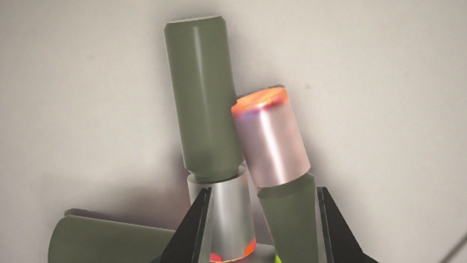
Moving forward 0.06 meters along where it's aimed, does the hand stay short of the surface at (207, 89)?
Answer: no
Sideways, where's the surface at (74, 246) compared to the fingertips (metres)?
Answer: 0.062 meters left
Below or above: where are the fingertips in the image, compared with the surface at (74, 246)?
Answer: above
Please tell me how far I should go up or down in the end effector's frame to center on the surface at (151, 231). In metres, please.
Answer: 0.043 meters down
